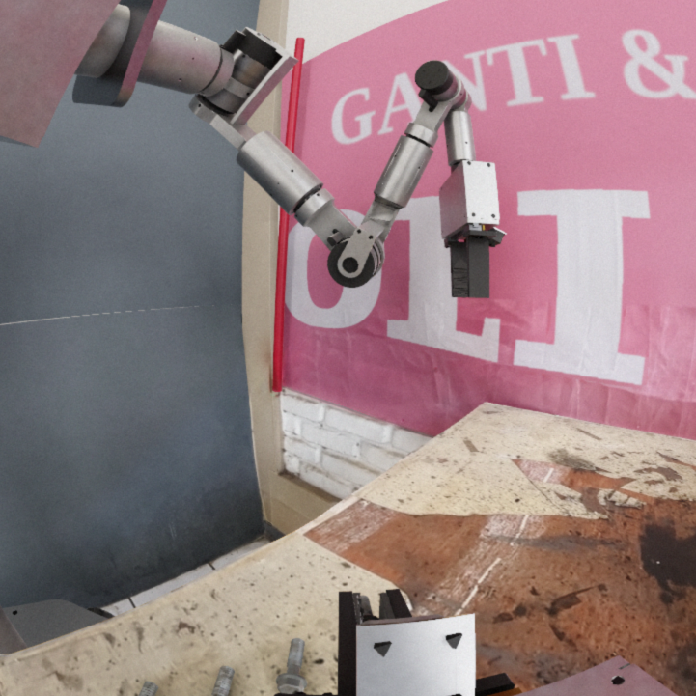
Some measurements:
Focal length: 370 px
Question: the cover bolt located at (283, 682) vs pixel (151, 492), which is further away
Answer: Pixel (151, 492) is the farther one.

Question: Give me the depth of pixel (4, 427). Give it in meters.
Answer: 0.547 meters.

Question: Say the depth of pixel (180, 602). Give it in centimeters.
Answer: Approximately 17.5 centimeters.

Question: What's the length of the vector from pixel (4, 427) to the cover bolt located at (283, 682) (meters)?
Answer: About 0.851 meters.

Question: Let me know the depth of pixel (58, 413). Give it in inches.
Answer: Its depth is about 26.1 inches.

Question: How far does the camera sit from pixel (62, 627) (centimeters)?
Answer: Close to 35.6 centimeters.

